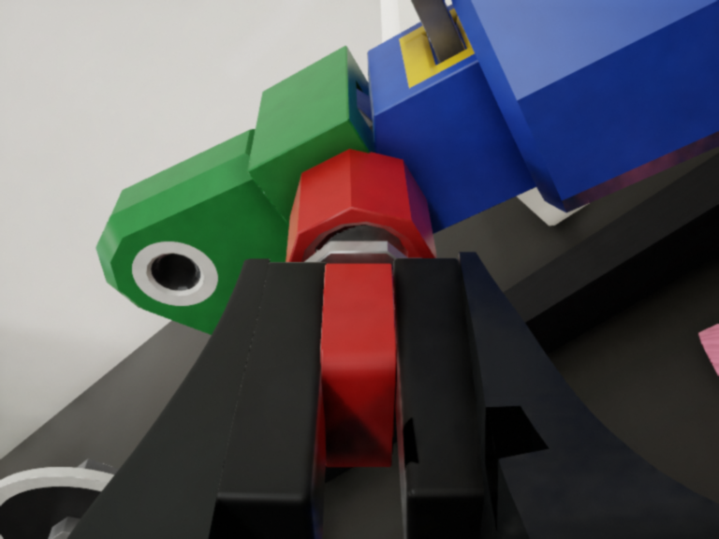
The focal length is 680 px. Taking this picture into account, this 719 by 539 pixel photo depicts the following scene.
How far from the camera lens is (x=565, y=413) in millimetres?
70

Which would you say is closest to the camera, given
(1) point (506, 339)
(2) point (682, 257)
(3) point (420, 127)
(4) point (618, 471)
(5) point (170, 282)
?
(4) point (618, 471)

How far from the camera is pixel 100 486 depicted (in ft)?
0.899

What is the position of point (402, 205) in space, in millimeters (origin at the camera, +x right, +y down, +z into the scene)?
(7, -11, 115)

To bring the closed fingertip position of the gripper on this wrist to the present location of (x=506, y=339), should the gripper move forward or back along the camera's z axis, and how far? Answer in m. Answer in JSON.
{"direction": "back", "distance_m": 0.029}

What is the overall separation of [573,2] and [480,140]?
0.029 metres

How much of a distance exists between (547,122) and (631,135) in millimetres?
15

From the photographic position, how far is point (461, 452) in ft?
0.250

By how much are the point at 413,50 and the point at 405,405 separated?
0.080m

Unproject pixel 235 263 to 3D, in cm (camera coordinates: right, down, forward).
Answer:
(-2.8, -0.1, 15.2)

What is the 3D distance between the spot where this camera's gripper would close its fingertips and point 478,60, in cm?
4.6

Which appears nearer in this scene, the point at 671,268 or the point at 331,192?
the point at 331,192

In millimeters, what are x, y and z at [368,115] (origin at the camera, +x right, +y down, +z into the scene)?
(2, -31, 135)

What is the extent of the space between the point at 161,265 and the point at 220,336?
0.072 meters

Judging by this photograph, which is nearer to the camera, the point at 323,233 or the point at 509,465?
the point at 509,465

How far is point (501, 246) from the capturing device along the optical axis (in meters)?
0.364

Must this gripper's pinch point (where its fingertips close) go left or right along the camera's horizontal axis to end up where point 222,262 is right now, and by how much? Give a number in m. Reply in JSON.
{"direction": "left", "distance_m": 0.031}

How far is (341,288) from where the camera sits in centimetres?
9.8

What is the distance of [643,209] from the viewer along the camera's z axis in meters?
0.271

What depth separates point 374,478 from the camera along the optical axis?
33.2 centimetres

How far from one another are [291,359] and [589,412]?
1.48 inches

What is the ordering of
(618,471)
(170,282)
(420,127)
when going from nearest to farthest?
1. (618,471)
2. (420,127)
3. (170,282)

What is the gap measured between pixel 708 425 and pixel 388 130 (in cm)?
17.0

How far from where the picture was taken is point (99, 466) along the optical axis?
11.97 inches

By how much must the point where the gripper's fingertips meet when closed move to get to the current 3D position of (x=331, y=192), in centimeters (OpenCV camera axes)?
(-0.5, -1.9, 0.4)

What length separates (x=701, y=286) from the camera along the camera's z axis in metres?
0.261

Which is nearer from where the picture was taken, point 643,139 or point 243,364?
point 243,364
